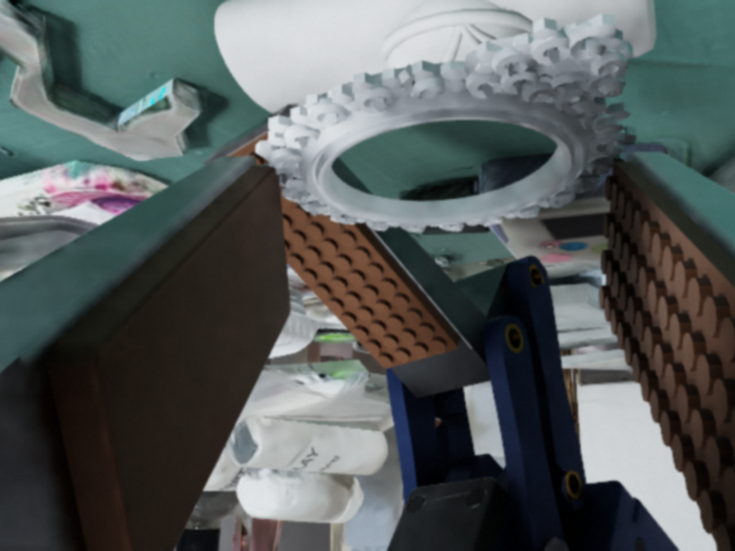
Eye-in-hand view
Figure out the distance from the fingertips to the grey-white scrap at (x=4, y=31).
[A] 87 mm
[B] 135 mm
A

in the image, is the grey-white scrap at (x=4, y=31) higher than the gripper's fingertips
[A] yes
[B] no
A

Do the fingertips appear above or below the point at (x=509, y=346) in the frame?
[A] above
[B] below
A

